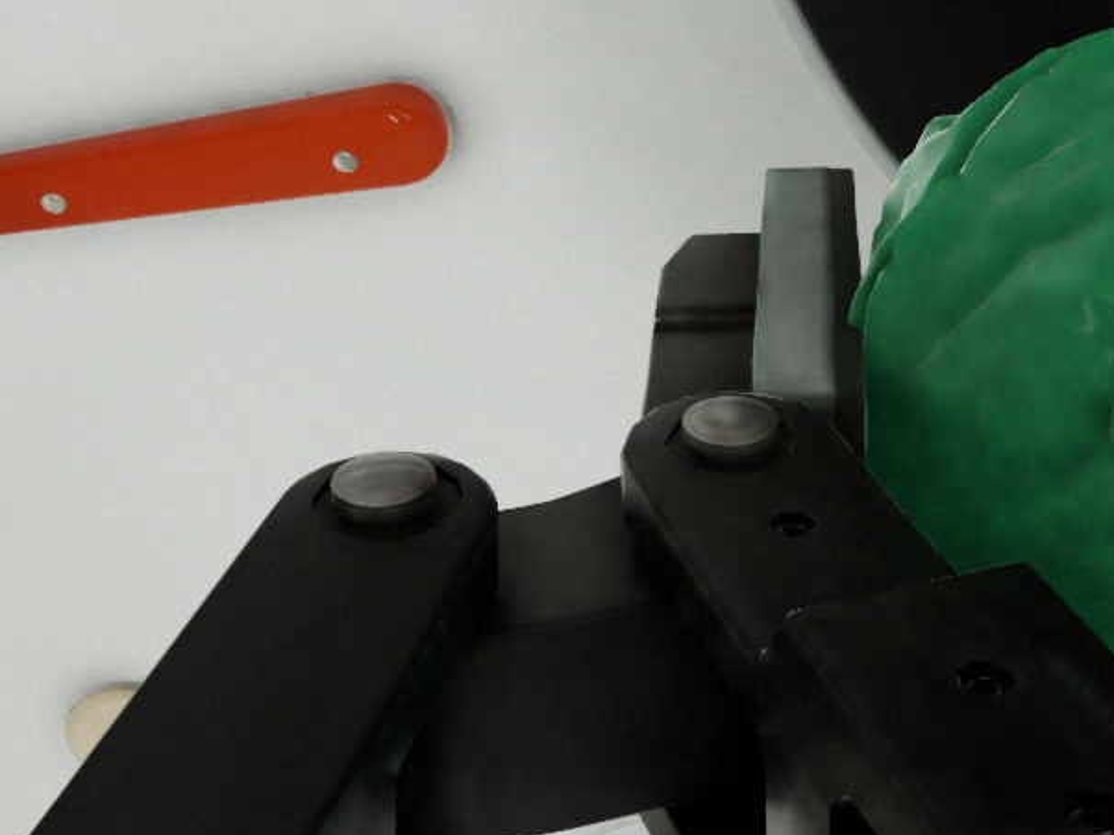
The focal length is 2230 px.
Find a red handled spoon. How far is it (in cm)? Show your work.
Pixel: (173, 156)
Edge pixels: (128, 129), (140, 218)
Size in the image = sqrt((140 - 128)^2 + (218 - 129)^2) = 90 px
Physical size ≈ 1.5 cm
Depth = focal length * physical size / size in the image = 2230 * 1.5 / 90 = 37.2 cm
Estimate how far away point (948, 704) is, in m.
0.093
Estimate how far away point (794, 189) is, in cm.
15.6
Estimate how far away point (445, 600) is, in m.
0.109
